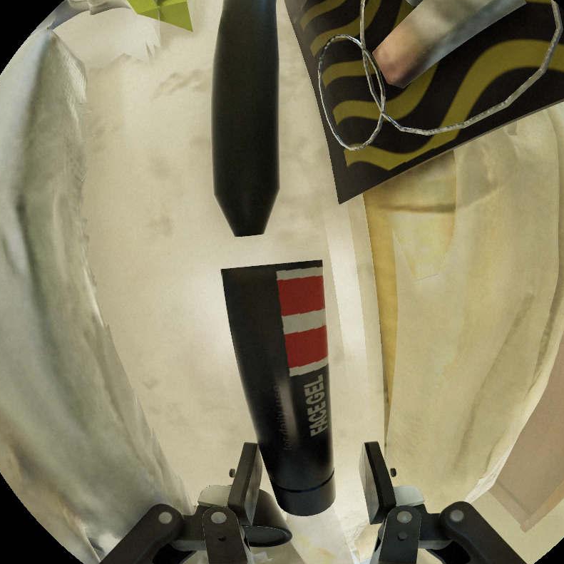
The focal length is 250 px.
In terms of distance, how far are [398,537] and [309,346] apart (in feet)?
0.25

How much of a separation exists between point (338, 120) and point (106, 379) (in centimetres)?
12.2

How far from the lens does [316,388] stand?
86mm

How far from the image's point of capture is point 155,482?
0.226 ft

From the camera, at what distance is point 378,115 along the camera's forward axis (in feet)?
0.19

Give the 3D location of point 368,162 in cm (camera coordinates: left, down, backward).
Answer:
(-2.7, -3.8, -7.0)

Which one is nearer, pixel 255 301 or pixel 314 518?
pixel 255 301

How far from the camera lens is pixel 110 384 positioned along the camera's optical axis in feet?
0.23

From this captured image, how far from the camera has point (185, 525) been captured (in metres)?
0.06

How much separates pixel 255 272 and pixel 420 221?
0.06m

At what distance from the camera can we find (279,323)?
0.276 ft

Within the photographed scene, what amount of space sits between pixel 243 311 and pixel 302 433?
5.1 centimetres

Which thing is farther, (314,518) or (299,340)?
(314,518)

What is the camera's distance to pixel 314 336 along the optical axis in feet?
0.28

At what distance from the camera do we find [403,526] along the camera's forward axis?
4.8 centimetres

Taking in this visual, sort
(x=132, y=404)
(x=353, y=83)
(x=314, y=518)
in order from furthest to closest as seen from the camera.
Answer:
(x=314, y=518) > (x=132, y=404) > (x=353, y=83)

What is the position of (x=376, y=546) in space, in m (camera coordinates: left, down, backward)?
(-0.031, 0.103, -0.054)
